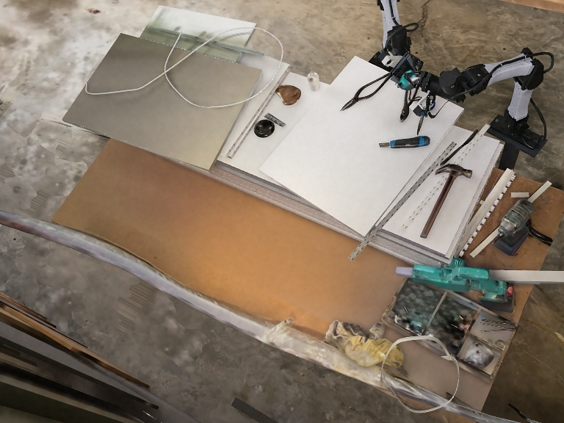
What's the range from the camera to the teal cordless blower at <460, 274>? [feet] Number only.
6.5
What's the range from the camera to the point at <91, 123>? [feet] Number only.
8.1
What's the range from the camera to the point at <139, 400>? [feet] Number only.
7.6
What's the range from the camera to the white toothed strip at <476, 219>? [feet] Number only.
7.5
